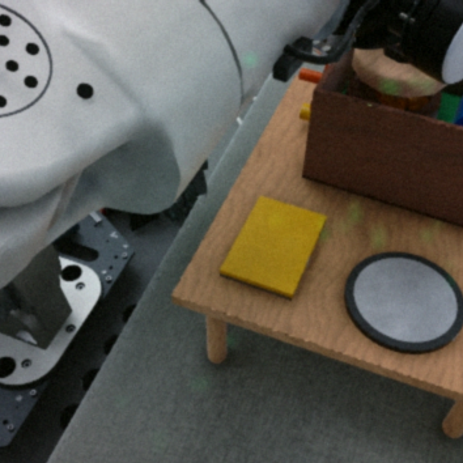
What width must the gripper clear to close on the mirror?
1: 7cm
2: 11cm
1

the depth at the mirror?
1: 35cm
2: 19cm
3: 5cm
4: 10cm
1

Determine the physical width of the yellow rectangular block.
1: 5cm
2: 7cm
1

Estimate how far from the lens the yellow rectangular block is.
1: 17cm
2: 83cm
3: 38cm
3

